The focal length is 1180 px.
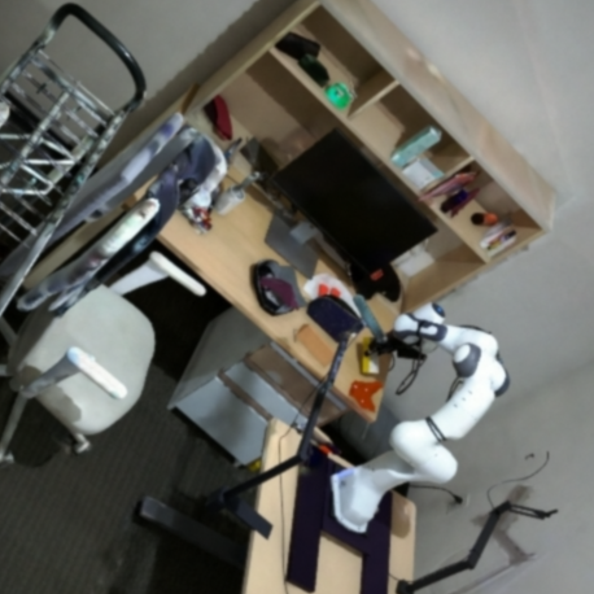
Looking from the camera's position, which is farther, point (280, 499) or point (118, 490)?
point (118, 490)

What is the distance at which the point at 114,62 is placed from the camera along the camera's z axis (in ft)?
14.97

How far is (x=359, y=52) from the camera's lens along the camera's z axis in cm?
424.5

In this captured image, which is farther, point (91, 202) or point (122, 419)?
point (122, 419)

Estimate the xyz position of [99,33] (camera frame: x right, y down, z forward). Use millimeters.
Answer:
(-469, -626, 2798)

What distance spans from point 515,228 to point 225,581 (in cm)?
174.0

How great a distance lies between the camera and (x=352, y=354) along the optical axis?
4.42m

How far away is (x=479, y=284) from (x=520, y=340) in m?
0.34

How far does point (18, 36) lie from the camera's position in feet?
15.06

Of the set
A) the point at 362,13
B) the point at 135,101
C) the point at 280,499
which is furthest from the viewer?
the point at 362,13

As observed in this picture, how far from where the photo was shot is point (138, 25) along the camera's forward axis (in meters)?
4.43

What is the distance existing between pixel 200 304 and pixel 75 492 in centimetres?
119.1

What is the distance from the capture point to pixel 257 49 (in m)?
4.13

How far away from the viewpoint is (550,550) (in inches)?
170.71

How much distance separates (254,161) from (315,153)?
43.3 centimetres

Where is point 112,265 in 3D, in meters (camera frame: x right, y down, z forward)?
(-0.538, -0.092, 3.428)

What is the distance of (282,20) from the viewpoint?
4.15 metres
